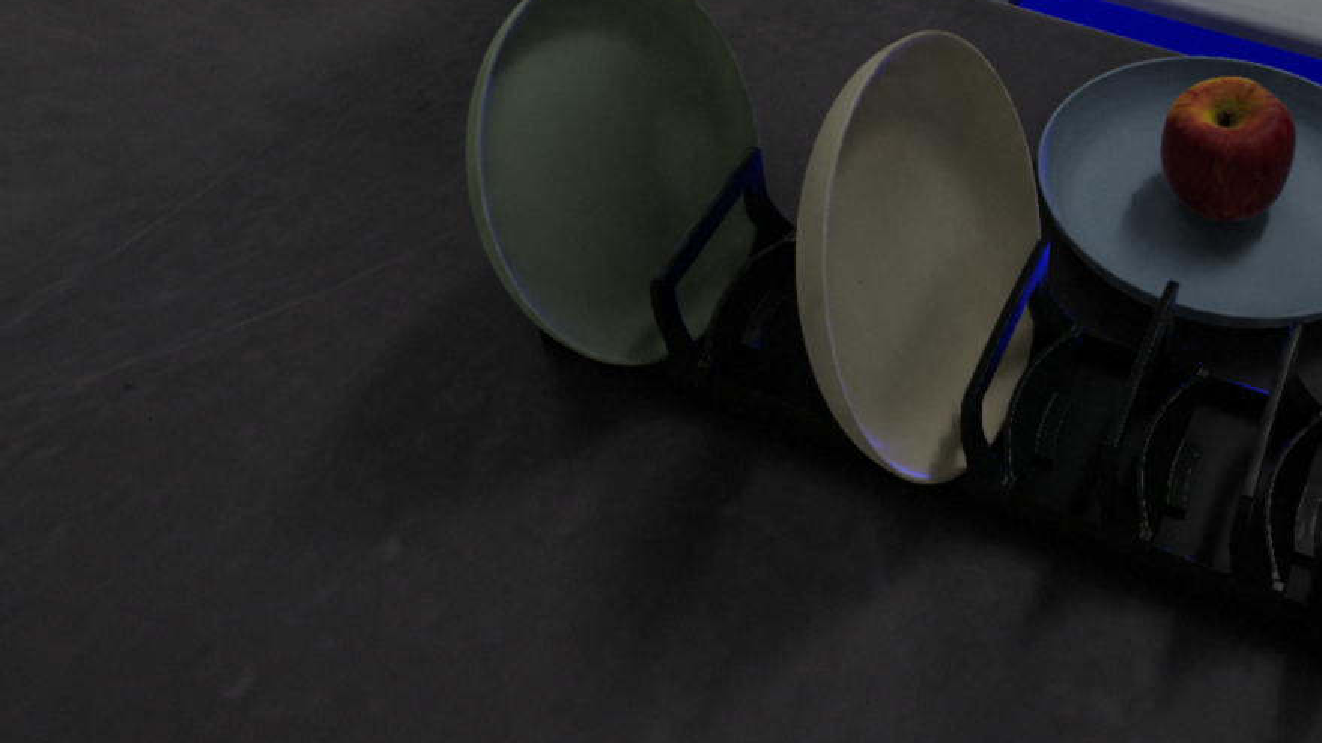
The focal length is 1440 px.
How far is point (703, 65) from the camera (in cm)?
75.3
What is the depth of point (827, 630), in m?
0.614
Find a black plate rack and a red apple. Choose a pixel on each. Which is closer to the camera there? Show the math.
Black plate rack: pixel (1073, 457), depth ≈ 66.0 cm
Red apple: pixel (1231, 134), depth ≈ 72.7 cm
Comparison: 66.0 < 72.7
Closer: black plate rack
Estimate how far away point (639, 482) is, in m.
0.672
